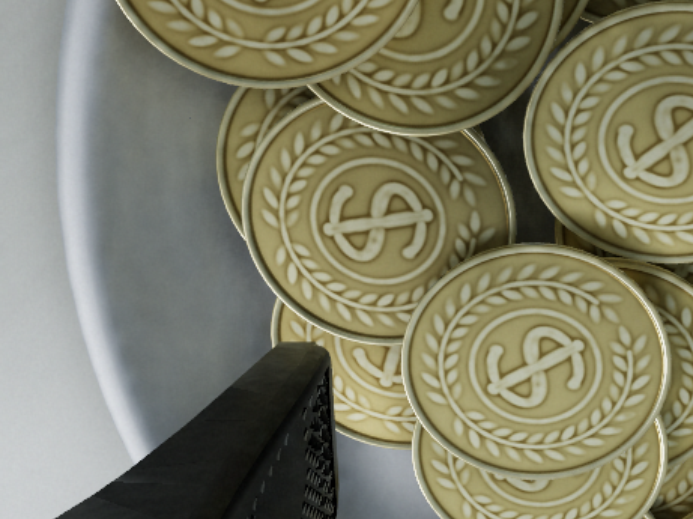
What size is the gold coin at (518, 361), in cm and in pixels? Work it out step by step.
Actual span ≈ 3.4 cm
Edge pixels: (401, 361), (671, 361)
Apparent span = 671 − 401 = 270 px
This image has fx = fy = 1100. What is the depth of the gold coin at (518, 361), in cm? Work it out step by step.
Depth = focal length × actual span ÷ apparent span = 1100 × 3.4 ÷ 270 = 13.9 cm
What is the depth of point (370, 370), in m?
0.150
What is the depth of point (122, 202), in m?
0.130
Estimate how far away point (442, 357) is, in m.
0.140
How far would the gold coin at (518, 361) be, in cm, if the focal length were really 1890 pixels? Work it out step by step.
Depth = focal length × actual span ÷ apparent span = 1890 × 3.4 ÷ 270 = 23.8 cm
